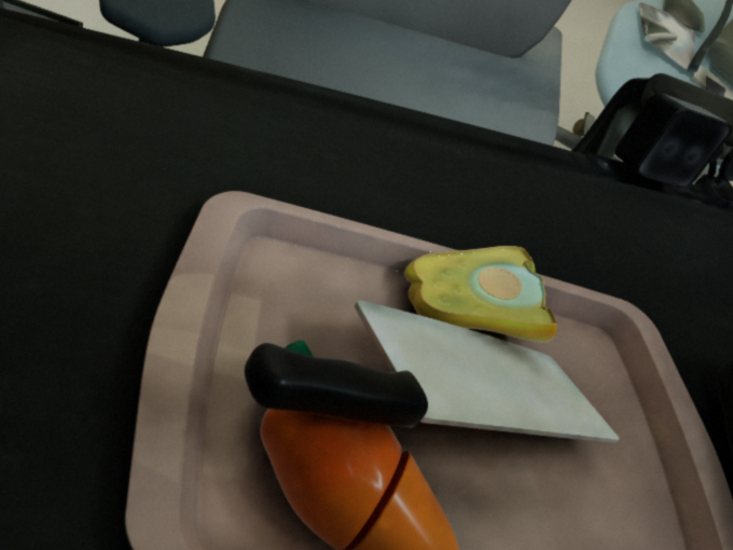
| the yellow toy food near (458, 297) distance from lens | 0.243 m |
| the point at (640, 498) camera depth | 0.239 m |
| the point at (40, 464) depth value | 0.160 m |
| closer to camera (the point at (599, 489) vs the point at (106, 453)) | the point at (106, 453) |
